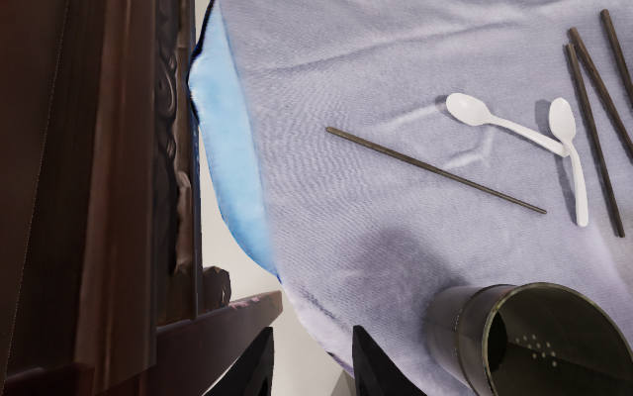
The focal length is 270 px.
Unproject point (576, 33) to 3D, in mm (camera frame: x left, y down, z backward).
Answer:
(-337, -214, -348)

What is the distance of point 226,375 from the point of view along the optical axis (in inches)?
2.61

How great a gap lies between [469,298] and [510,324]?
0.291 feet

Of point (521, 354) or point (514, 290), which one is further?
point (521, 354)

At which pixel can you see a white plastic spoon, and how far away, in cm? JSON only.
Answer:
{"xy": [566, 127], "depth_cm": 31.1}

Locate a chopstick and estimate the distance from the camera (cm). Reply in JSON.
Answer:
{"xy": [623, 133], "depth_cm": 30.8}

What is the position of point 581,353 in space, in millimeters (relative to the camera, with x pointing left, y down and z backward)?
(-179, 106, -182)

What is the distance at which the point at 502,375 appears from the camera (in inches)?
8.99

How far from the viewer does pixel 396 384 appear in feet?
0.204

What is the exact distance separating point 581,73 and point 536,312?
0.311 meters

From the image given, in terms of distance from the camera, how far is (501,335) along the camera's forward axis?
0.248m

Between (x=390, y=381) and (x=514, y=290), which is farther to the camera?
(x=514, y=290)

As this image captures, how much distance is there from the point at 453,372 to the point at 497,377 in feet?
0.183

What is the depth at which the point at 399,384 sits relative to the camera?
6.2 centimetres

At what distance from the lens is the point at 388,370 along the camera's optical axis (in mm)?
68

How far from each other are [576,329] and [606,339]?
0.72 inches

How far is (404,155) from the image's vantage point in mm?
296

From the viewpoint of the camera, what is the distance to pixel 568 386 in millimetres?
182

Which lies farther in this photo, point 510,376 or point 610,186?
point 610,186
